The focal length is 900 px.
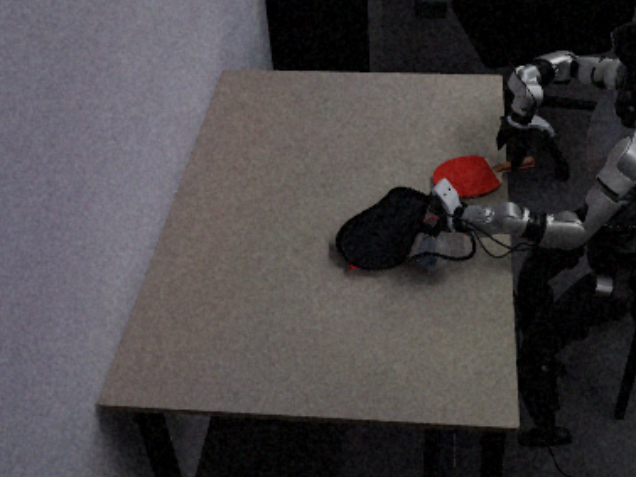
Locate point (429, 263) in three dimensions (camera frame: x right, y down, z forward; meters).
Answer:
(0.237, 0.054, 1.915)

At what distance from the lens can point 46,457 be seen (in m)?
1.55

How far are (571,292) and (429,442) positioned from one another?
2.241 ft

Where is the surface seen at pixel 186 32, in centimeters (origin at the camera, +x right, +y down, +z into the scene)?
(-33.1, -51.7, 225.8)

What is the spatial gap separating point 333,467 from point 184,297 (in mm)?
822

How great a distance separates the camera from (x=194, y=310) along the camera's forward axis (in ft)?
6.29

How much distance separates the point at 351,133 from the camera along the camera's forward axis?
2346 mm

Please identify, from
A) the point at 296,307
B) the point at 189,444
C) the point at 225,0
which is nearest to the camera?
the point at 296,307

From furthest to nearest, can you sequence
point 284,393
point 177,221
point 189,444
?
1. point 189,444
2. point 177,221
3. point 284,393

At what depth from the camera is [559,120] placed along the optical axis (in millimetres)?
3622

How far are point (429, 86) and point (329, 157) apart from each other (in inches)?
16.10

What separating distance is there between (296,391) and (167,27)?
36.37 inches

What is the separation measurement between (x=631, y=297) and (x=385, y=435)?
0.84 metres

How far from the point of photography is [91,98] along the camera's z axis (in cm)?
167.7

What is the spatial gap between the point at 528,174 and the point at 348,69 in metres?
0.79

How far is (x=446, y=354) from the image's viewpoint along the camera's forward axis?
1.78m

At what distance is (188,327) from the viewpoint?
1.88 m

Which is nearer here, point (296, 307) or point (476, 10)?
point (296, 307)

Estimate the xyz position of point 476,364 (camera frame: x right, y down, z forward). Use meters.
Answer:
(0.309, 0.246, 1.759)

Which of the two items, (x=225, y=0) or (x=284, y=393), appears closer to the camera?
(x=284, y=393)

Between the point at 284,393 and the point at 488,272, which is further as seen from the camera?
the point at 488,272

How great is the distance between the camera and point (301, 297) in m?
1.92

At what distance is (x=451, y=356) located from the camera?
5.837 ft
